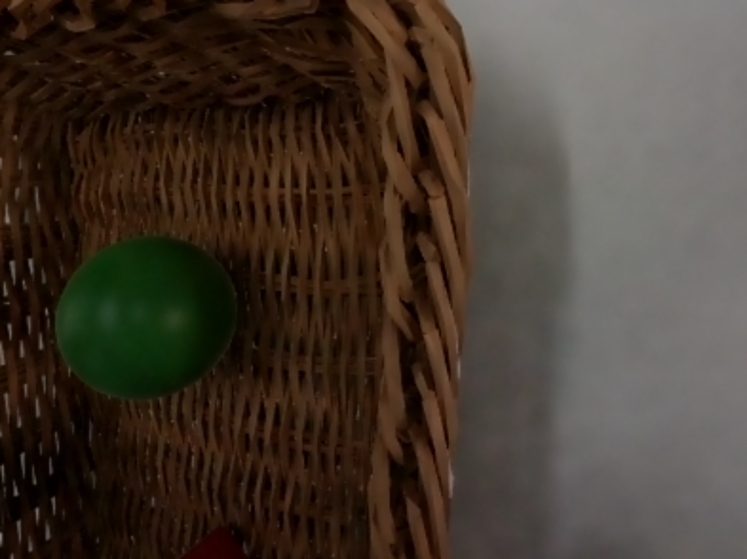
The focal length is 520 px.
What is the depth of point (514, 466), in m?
0.155
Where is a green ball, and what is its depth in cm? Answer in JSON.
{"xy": [164, 322], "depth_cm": 12.4}
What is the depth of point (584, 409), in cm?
14.5
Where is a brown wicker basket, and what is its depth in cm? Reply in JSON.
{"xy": [248, 12], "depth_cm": 9.8}
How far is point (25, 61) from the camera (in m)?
0.142
